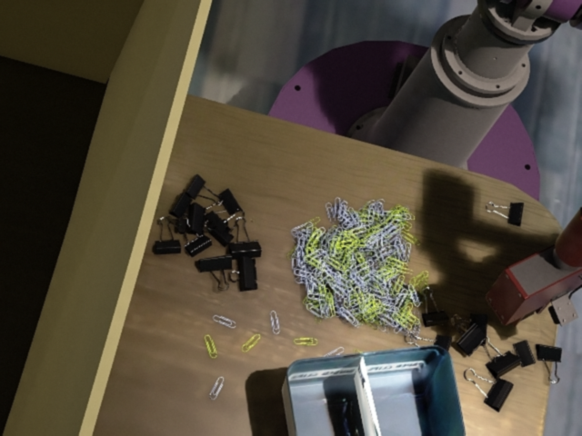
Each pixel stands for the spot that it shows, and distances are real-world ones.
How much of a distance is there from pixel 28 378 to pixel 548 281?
60.5 cm

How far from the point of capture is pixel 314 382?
131.1 centimetres

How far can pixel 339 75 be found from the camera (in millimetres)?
1994

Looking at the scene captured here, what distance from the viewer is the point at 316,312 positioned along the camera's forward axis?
1.350 m

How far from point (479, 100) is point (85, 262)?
0.797 m

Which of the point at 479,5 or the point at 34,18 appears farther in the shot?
the point at 479,5

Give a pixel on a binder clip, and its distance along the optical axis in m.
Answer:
[194, 244], 1.344 m

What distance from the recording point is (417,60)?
1.993m

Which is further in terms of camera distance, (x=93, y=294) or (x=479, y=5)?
(x=479, y=5)

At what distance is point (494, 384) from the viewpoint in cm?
135.7

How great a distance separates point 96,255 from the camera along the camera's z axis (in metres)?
0.878

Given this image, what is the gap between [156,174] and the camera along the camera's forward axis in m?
0.709

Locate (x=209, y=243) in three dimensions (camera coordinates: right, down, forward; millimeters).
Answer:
(-108, 35, 1349)

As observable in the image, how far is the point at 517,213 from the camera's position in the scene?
1449mm

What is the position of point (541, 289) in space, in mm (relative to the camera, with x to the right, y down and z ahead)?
(294, 84, 1190)

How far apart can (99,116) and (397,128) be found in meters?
0.572

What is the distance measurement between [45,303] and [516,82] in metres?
0.772

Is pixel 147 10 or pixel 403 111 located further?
pixel 403 111
